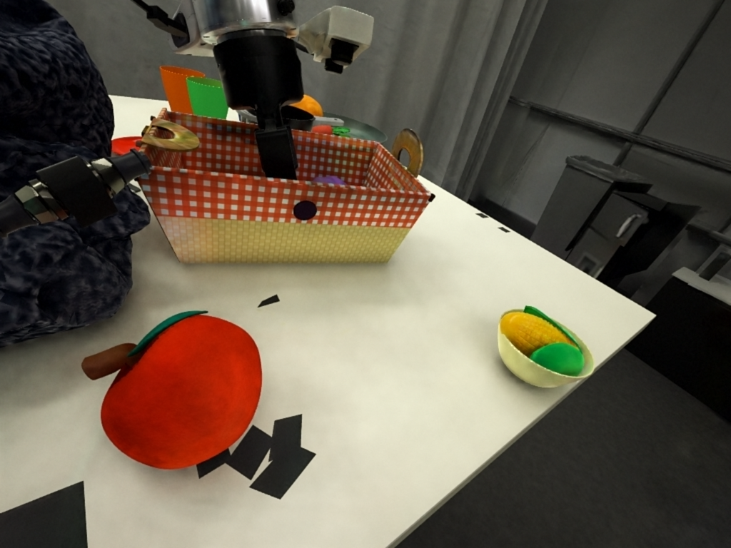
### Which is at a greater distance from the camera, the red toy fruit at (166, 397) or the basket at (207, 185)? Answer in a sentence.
Comparing the red toy fruit at (166, 397) with the basket at (207, 185), the object at greater depth is the basket.

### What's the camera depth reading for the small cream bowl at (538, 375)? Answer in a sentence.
The small cream bowl at (538, 375) has a depth from the camera of 27.7 cm.

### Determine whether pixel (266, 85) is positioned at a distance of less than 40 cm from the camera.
yes

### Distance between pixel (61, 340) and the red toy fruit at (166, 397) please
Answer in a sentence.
A straight line from pixel (61, 340) to the red toy fruit at (166, 397) would be 14.4 cm long.

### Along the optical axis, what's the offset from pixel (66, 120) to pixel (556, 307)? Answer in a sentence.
From the camera, pixel (556, 307) is more distant than pixel (66, 120) by 15.2 cm.

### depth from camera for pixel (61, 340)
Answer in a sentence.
The distance between the lens and pixel (61, 340) is 23.5 cm.

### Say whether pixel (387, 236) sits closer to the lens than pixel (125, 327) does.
no

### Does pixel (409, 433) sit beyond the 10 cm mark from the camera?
yes

